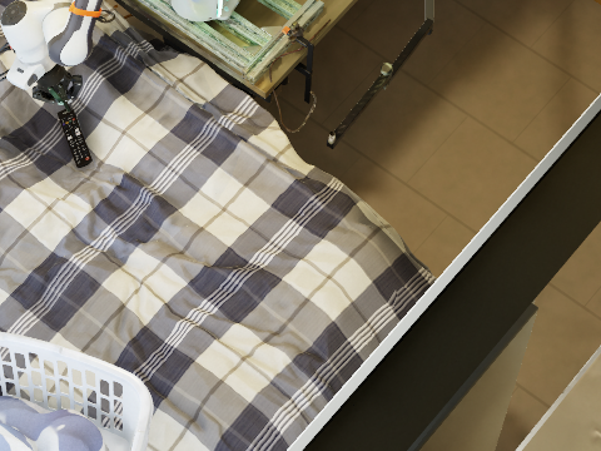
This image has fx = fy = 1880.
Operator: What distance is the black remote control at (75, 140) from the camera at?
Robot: 4.56 m
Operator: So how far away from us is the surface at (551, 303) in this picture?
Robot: 5.17 m
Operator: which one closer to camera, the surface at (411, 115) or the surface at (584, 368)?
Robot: The surface at (584, 368)
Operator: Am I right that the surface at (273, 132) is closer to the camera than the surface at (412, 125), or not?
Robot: Yes
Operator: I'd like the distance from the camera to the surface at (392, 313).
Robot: 4.41 m
